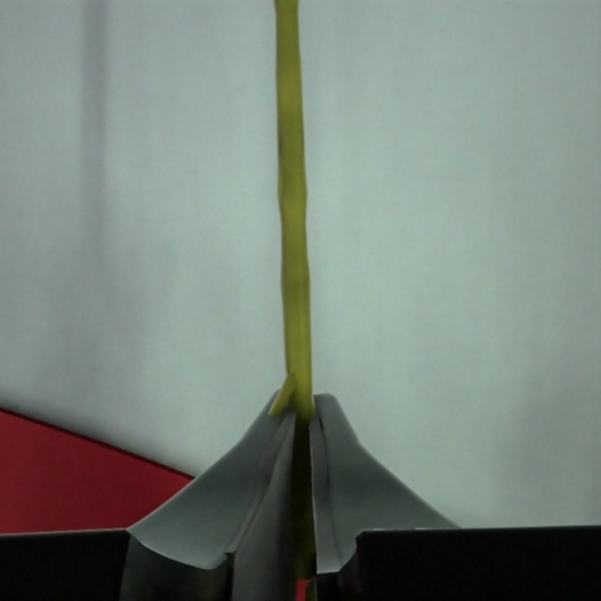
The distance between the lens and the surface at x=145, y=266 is 21 cm.
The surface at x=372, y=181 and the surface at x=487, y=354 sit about 7 cm from each other.
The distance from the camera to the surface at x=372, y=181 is 20 cm.
